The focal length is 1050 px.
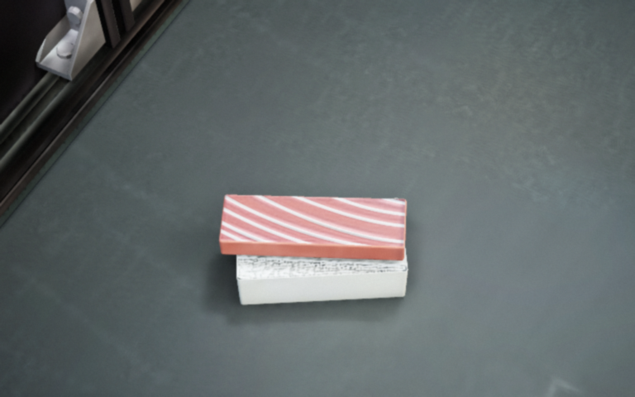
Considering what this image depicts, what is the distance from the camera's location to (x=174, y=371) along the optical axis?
0.43 meters

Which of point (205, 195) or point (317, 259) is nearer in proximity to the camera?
point (317, 259)

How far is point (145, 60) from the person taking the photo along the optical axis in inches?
20.92

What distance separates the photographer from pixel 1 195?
1.570 ft

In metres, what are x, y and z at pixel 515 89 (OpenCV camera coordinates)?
(0.097, -0.053, 0.517)

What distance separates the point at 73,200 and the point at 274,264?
108mm

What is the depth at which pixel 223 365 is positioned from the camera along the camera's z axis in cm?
43.3

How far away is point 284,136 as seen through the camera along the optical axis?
50.2 cm

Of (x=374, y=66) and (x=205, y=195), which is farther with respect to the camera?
(x=374, y=66)

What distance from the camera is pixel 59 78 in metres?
0.51

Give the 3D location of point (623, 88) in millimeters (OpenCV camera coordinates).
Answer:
(150, -54, 517)

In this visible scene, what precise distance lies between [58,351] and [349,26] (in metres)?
0.22

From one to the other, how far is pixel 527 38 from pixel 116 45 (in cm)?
20.6

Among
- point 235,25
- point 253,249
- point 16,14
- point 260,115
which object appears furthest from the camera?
point 235,25

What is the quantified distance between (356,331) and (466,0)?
20.5 centimetres

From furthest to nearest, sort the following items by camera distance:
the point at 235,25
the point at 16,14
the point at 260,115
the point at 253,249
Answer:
the point at 235,25, the point at 260,115, the point at 16,14, the point at 253,249

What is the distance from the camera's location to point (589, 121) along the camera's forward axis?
505 millimetres

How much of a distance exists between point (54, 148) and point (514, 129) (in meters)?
0.22

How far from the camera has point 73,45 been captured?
1.636 ft

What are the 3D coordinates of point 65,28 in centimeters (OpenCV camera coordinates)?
(-12.1, -8.2, 50.6)

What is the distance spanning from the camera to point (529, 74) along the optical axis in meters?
0.52

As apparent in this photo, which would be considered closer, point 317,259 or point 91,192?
point 317,259

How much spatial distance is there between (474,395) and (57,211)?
0.667ft
